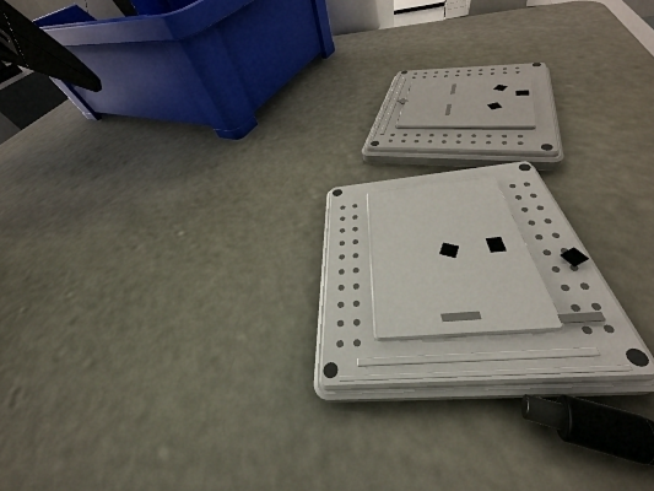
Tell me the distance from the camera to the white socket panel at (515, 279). 0.081m
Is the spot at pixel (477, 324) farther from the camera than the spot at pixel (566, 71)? No
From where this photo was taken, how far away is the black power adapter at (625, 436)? 0.055m
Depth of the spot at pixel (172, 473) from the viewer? 0.082m
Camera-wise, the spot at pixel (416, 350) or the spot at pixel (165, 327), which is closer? The spot at pixel (416, 350)
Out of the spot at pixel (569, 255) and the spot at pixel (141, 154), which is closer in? The spot at pixel (569, 255)
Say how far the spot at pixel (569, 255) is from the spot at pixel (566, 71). 0.140m
